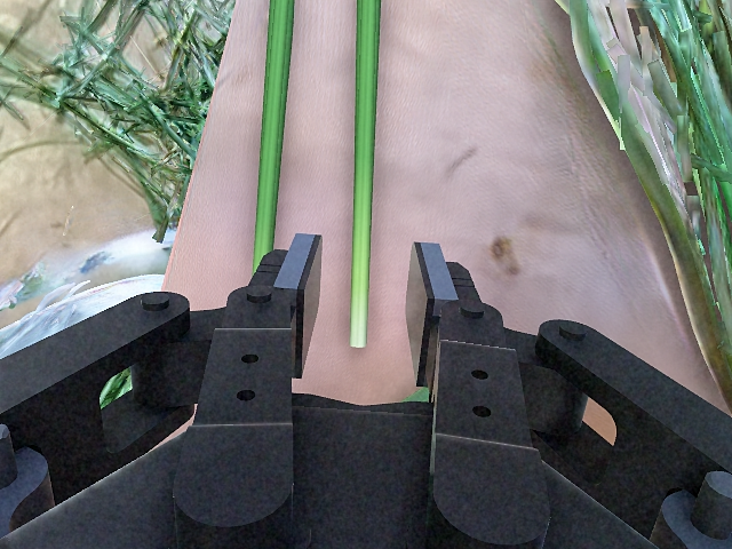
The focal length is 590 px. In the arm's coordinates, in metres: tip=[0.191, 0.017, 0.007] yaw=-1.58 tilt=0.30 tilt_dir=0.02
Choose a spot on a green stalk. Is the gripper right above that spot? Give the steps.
Green stalk: at (286, 9)
Spot straight below the gripper: (364, 258)
Error right in the picture ≈ -0.036 m
Error up in the picture ≈ 0.089 m
Picture right, in the arm's axes = (cos(yaw), sin(yaw)) = (cos(-1.58), sin(-1.58)) = (-0.009, -1.000)
Picture up, in the arm's axes = (-sin(yaw), cos(yaw)) = (1.000, -0.009)
Move = error right * picture right + error up * picture up = -0.036 * (-0.009, -1.000) + 0.089 * (1.000, -0.009) = (0.089, 0.035) m
Goal = tip + move = (0.191, 0.017) + (0.089, 0.035) = (0.280, 0.052) m
Length of the move = sqrt(0.089^2 + 0.035^2) = 0.096 m
Lined up (within 0.02 m)? 0.096 >= 0.02, so no
